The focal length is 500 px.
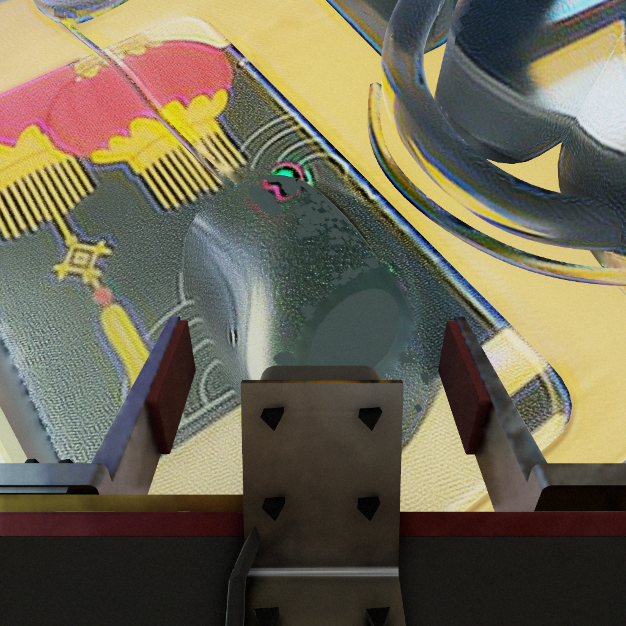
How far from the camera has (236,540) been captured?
0.095m

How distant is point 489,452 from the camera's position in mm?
142

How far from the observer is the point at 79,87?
0.864 feet

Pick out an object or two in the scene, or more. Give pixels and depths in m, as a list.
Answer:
- black headset (571,81): 0.218 m

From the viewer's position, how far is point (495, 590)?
0.087m

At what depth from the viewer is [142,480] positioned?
13.9 centimetres

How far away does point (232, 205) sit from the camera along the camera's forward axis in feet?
0.722

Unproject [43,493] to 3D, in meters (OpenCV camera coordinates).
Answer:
(-0.059, 0.039, 0.108)

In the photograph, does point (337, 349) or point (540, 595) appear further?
point (337, 349)

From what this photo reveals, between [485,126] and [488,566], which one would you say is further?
[485,126]

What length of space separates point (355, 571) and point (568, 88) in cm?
22.0

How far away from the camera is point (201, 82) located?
0.262 metres

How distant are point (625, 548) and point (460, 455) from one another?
0.083m

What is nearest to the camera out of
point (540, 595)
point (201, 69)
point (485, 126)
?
point (540, 595)

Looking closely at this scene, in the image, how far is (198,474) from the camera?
0.177 metres

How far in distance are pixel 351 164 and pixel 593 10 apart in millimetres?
122

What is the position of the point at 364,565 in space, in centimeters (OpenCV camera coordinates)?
(0.9, 4.4, 8.8)

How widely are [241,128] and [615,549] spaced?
0.225 metres
